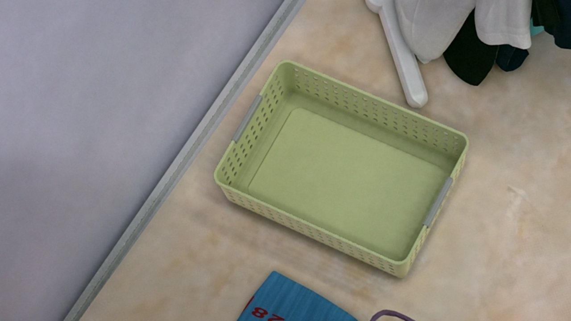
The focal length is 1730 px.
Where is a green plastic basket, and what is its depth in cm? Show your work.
Location: (385, 183)
Edges: (242, 119), (440, 209)
Apparent span = sqrt((440 - 242)^2 + (209 - 119)^2) = 217 px
True span: about 30.8 cm
Depth = focal length * true span / apparent span = 1730 * 30.8 / 217 = 245.5 cm
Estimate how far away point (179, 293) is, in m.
2.40
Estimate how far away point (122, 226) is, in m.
2.48
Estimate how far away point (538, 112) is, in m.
2.46
